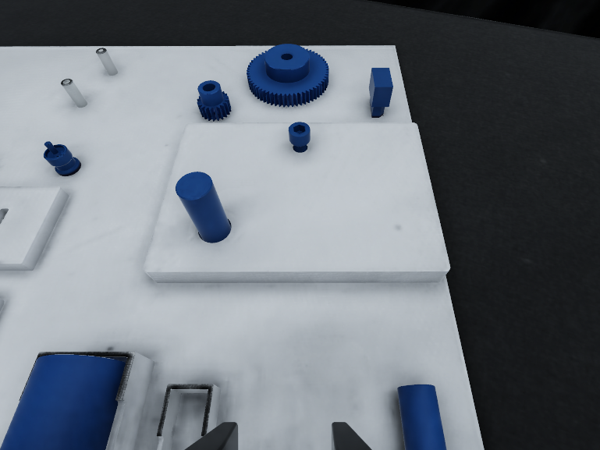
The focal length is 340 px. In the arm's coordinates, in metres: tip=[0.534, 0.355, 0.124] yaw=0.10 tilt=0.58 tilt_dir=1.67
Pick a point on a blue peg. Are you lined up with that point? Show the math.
Blue peg: at (206, 199)
Going straight down, the gripper lands at: (295, 441)
Offset right in the picture ≈ -0.038 m
Offset up in the picture ≈ 0.089 m
Picture right, in the arm's axes = (cos(yaw), sin(yaw)) = (cos(0.10), sin(0.10)) = (0.995, 0.100)
Picture up, in the arm's axes = (-sin(yaw), cos(yaw)) = (-0.100, 0.995)
Move = offset right * picture right + offset up * picture up = -0.038 * (0.995, 0.100) + 0.089 * (-0.100, 0.995) = (-0.047, 0.085) m
New position = tip + move = (0.534, 0.355) + (-0.047, 0.085) = (0.487, 0.440) m
Length of the move = sqrt((-0.047)^2 + 0.085^2) = 0.097 m
Lined up (within 0.02 m)? 0.097 >= 0.02, so no
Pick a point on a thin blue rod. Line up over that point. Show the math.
Thin blue rod: at (417, 414)
Going straight down, the gripper lands at: (295, 441)
Offset right in the picture ≈ 0.047 m
Offset up in the picture ≈ 0.009 m
Picture right, in the arm's axes = (cos(yaw), sin(yaw)) = (cos(0.10), sin(0.10)) = (0.995, 0.100)
Picture up, in the arm's axes = (-sin(yaw), cos(yaw)) = (-0.100, 0.995)
Move = offset right * picture right + offset up * picture up = 0.047 * (0.995, 0.100) + 0.009 * (-0.100, 0.995) = (0.046, 0.014) m
New position = tip + move = (0.534, 0.355) + (0.046, 0.014) = (0.580, 0.369) m
Length of the move = sqrt(0.046^2 + 0.014^2) = 0.048 m
Lined up before moving (within 0.02 m)? 0.048 >= 0.02, so no
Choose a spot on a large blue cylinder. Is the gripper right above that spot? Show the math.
Large blue cylinder: at (59, 398)
Going straight down, the gripper lands at: (295, 441)
Offset right in the picture ≈ -0.081 m
Offset up in the picture ≈ 0.013 m
Picture right, in the arm's axes = (cos(yaw), sin(yaw)) = (cos(0.10), sin(0.10)) = (0.995, 0.100)
Picture up, in the arm's axes = (-sin(yaw), cos(yaw)) = (-0.100, 0.995)
Move = offset right * picture right + offset up * picture up = -0.081 * (0.995, 0.100) + 0.013 * (-0.100, 0.995) = (-0.082, 0.005) m
New position = tip + move = (0.534, 0.355) + (-0.082, 0.005) = (0.452, 0.360) m
Length of the move = sqrt((-0.082)^2 + 0.005^2) = 0.082 m
Lined up (within 0.02 m)? 0.082 >= 0.02, so no
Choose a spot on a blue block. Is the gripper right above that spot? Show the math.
Blue block: at (382, 85)
Going straight down, the gripper lands at: (295, 441)
Offset right in the picture ≈ 0.053 m
Offset up in the picture ≈ 0.196 m
Picture right, in the arm's axes = (cos(yaw), sin(yaw)) = (cos(0.10), sin(0.10)) = (0.995, 0.100)
Picture up, in the arm's axes = (-sin(yaw), cos(yaw)) = (-0.100, 0.995)
Move = offset right * picture right + offset up * picture up = 0.053 * (0.995, 0.100) + 0.196 * (-0.100, 0.995) = (0.033, 0.200) m
New position = tip + move = (0.534, 0.355) + (0.033, 0.200) = (0.567, 0.555) m
Length of the move = sqrt(0.033^2 + 0.200^2) = 0.203 m
Lined up (within 0.02 m)? 0.203 >= 0.02, so no
